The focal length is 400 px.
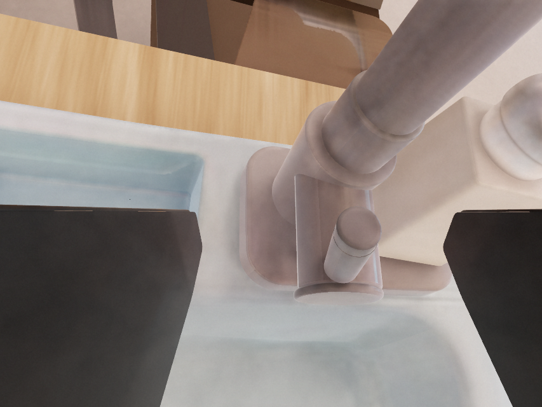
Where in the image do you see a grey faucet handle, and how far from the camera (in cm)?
(347, 238), 7.5 cm

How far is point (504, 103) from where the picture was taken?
0.100m

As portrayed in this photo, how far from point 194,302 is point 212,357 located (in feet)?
0.173

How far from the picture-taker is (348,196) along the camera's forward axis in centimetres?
11.2

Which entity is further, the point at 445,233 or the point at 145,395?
the point at 445,233

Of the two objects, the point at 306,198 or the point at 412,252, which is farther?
the point at 412,252

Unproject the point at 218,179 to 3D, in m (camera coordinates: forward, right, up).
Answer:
(0.157, -0.020, 0.009)

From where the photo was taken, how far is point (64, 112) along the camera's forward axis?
0.150m

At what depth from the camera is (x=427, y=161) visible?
0.122 m

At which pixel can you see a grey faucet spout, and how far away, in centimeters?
(420, 73), 8.0 centimeters

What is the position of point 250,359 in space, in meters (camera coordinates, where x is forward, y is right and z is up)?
(0.187, -0.010, -0.072)

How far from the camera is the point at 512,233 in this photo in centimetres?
6.4

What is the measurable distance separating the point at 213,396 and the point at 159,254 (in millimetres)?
136

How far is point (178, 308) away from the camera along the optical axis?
0.077 m

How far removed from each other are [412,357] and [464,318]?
3.1 centimetres

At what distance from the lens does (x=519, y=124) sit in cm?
9.5

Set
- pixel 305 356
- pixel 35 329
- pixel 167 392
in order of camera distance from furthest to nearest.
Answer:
1. pixel 305 356
2. pixel 167 392
3. pixel 35 329

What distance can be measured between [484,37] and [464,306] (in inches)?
5.11

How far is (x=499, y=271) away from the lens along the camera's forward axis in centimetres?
6.9
